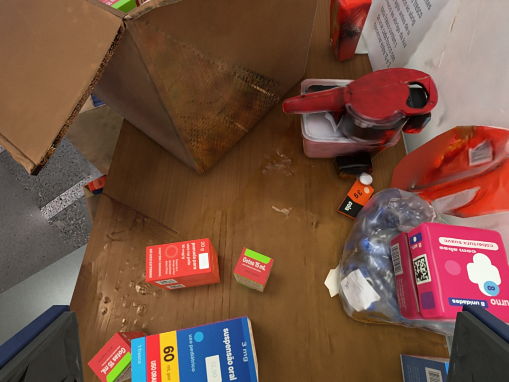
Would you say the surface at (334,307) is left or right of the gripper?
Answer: It's right for the surface at (334,307).
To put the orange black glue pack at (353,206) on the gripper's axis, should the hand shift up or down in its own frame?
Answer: You'd move down.
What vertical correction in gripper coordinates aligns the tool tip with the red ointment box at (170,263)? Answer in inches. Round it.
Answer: The gripper should go 4 inches down.
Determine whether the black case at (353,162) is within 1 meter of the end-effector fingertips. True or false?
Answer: true
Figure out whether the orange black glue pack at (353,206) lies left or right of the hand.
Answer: right
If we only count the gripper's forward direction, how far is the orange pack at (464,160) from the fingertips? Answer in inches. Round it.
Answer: 11 inches in the pointing direction.
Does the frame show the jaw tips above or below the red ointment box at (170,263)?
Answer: In the frame, the jaw tips are below the red ointment box at (170,263).
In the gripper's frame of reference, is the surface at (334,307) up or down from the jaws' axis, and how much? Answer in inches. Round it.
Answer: It's 7 inches down.
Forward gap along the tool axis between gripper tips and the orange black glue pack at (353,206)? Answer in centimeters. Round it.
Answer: Looks like 39 centimeters.
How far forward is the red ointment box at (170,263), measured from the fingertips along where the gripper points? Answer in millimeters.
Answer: About 265 millimeters along the axis.
